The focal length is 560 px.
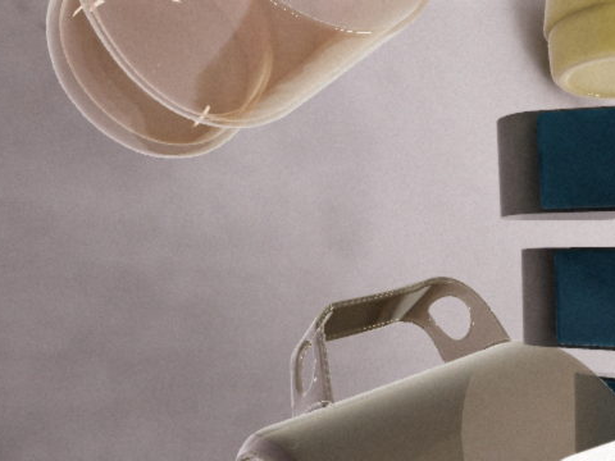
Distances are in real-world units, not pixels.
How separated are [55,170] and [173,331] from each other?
0.061 meters

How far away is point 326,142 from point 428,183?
0.190 ft

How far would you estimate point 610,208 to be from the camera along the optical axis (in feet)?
0.419

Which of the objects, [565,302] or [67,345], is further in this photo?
[67,345]

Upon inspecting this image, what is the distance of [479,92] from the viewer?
29.9 centimetres

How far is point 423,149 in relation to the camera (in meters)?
0.264

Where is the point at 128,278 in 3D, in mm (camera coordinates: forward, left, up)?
(173, 56, -15)

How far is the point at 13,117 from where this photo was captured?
0.165m

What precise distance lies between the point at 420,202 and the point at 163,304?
0.422 ft

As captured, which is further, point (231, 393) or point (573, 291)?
point (231, 393)

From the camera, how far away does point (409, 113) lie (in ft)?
0.867

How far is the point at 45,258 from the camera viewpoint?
161 mm

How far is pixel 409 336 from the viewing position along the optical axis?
0.231 metres

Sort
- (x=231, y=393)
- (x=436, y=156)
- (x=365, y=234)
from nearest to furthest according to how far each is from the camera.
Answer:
(x=231, y=393) < (x=365, y=234) < (x=436, y=156)

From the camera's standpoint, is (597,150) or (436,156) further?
(436,156)

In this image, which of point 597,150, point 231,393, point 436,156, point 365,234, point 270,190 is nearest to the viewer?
point 597,150

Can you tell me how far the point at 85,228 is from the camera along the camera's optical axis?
16.9 centimetres

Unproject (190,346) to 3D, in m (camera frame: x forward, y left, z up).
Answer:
(0.179, 0.038, -0.037)

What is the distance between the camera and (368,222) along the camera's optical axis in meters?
0.234

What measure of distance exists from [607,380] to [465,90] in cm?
18.4

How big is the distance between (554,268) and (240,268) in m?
0.101

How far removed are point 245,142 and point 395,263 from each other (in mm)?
81

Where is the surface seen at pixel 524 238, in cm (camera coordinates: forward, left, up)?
(29.1, -11.1, -0.4)
